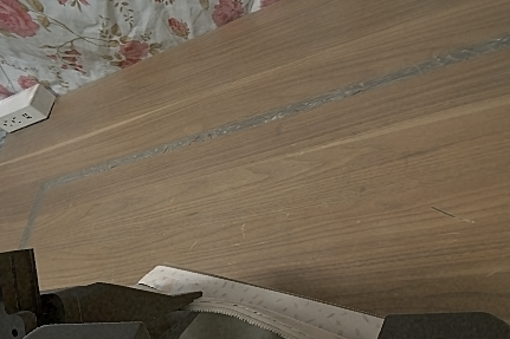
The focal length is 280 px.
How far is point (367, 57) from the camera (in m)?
0.399
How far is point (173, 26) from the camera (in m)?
0.560
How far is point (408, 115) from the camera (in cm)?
34.2
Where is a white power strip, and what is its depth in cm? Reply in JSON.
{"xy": [40, 105], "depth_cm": 66.3}
